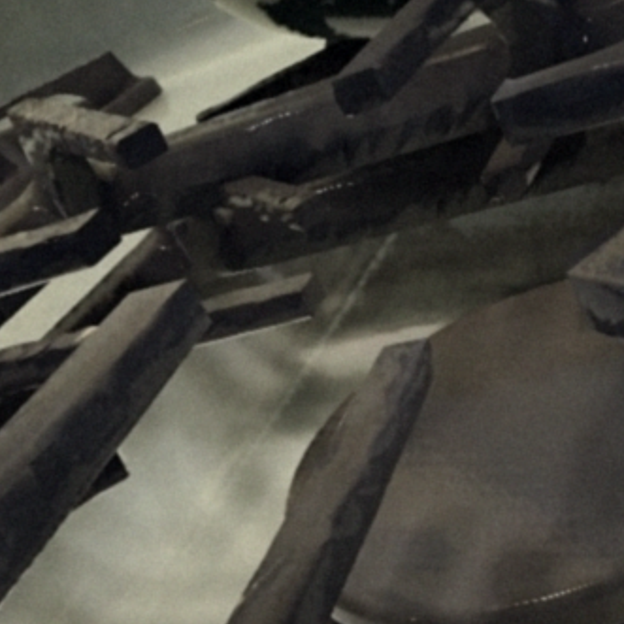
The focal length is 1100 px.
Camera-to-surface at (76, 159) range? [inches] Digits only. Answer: 9.1
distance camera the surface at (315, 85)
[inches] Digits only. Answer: 8.8
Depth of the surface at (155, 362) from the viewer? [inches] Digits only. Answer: 3.2
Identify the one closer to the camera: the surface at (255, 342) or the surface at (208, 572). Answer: surface at (208, 572)
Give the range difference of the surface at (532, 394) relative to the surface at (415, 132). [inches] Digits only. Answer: -1.8
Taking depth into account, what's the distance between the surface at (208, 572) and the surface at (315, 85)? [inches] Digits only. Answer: 3.9
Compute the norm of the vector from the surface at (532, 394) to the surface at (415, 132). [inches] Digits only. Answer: 2.6
